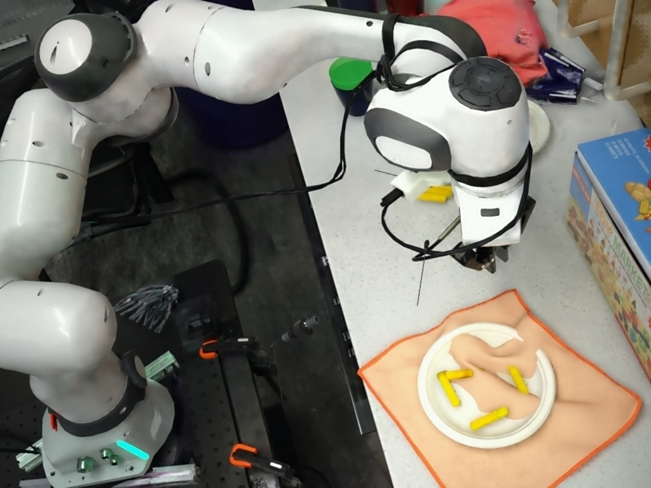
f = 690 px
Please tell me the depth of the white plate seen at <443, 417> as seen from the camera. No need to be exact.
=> 92 cm
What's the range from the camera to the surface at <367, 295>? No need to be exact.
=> 107 cm
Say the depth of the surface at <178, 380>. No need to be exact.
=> 119 cm
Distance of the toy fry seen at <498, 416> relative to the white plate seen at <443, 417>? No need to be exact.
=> 7 cm
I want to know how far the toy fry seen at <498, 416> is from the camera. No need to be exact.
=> 91 cm
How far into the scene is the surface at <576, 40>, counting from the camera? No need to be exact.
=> 129 cm
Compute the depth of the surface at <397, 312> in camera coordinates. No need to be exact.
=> 104 cm
